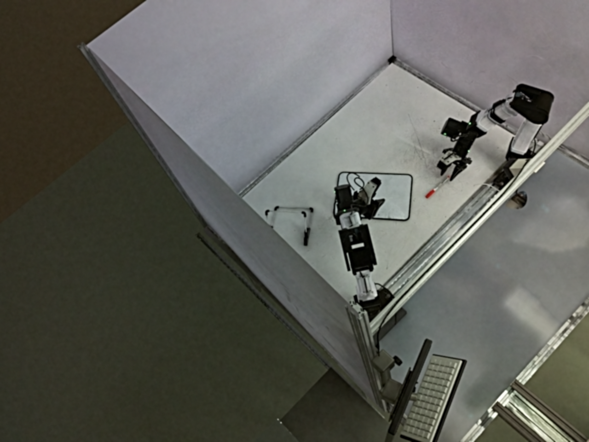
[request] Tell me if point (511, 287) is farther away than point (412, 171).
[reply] No
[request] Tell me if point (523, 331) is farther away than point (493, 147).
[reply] No
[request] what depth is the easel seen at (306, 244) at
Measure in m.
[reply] 2.19 meters
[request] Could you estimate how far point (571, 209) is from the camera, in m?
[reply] 2.07 meters
